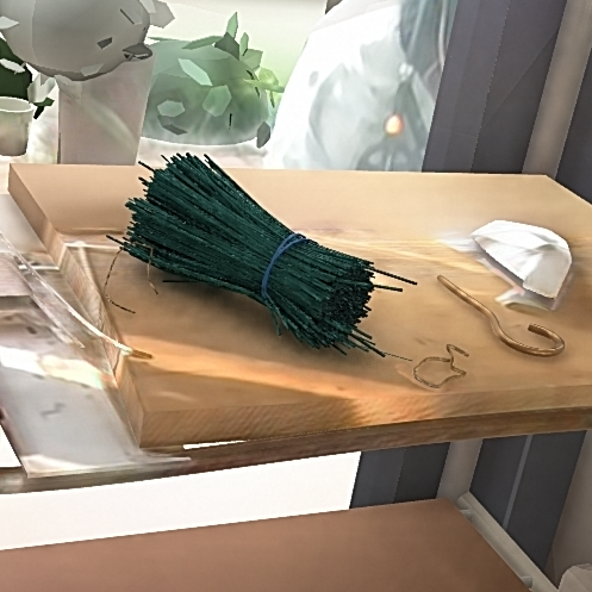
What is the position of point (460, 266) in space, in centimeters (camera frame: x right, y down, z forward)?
(9.4, -1.7, 73.2)

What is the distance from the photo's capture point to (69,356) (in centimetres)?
59.3

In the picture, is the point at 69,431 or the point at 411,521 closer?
the point at 69,431

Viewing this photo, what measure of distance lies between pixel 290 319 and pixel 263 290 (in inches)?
0.75

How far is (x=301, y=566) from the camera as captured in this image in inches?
36.54

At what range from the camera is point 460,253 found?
2.465 feet

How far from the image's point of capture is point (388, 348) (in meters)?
0.618

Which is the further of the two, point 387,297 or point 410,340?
point 387,297

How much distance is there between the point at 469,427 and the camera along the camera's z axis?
588 millimetres

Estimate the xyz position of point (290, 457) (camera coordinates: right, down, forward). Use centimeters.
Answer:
(-0.3, 7.0, 55.0)

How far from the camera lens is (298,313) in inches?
23.37

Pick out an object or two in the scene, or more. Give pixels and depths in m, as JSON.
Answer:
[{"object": "brown hook", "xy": [490, 315], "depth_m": 0.666}, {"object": "white folded paper", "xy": [542, 249], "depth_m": 0.737}]

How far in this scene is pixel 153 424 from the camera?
0.527 metres

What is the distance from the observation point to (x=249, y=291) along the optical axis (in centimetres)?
60.8

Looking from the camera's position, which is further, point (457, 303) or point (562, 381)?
point (457, 303)

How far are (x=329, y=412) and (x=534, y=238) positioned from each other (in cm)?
24.2

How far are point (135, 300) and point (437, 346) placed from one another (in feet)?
0.495

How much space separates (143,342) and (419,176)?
0.345 m
